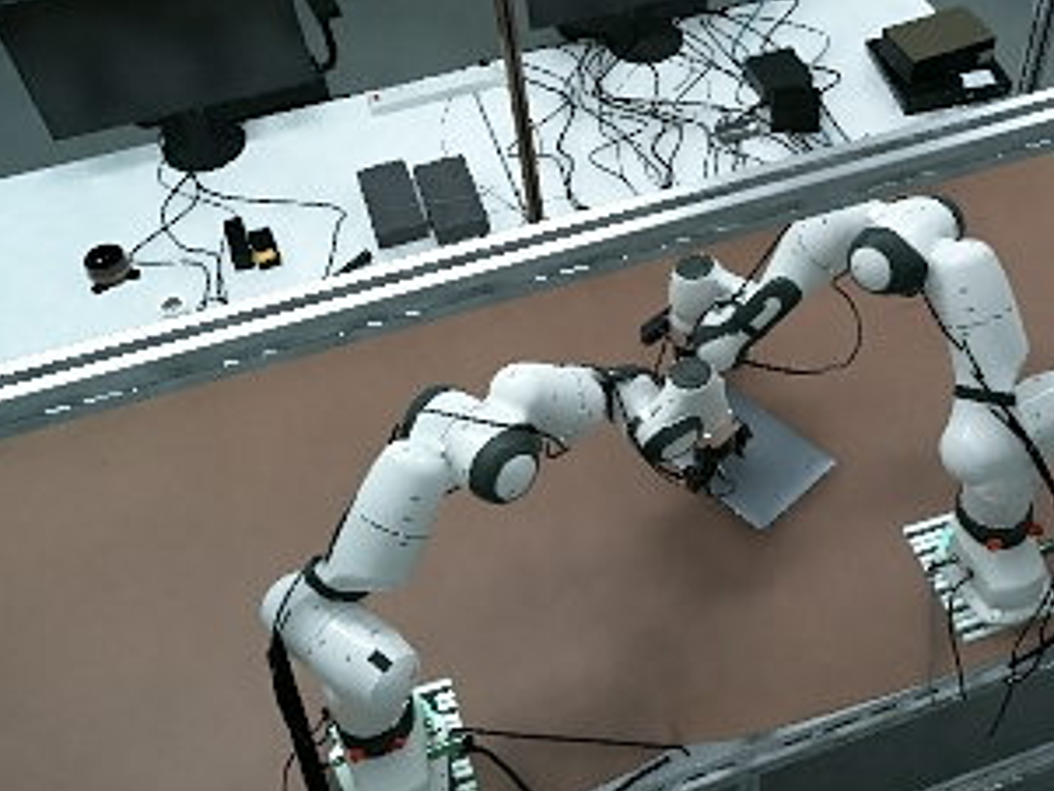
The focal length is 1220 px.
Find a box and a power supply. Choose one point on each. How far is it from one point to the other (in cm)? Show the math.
Box: pixel (961, 29), depth ≈ 293.6 cm
Power supply: pixel (393, 180), depth ≈ 276.0 cm
Offset across the image ≈ 137.9 cm
Depth offset = 293.6 − 276.0 = 17.6 cm
Distance = √(offset across the image² + depth offset²) = √(137.9² + 17.6²) = 139.0 cm
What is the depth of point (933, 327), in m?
2.482
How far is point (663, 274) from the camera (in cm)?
260.2
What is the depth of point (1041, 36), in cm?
271.2
